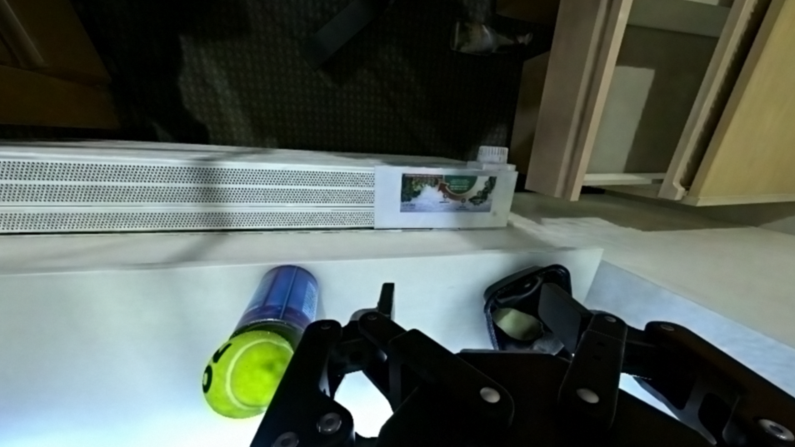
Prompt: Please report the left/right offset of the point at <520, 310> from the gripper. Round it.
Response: 14cm to the right.

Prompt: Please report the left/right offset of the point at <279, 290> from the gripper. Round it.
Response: 18cm to the left.

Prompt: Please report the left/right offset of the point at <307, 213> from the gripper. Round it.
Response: 23cm to the left.

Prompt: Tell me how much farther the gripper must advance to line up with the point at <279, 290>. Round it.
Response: 10cm.

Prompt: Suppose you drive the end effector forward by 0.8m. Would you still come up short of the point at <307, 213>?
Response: No.

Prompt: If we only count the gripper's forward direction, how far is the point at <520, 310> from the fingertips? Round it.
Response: 22cm.

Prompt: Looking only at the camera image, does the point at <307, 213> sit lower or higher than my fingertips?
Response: Higher.

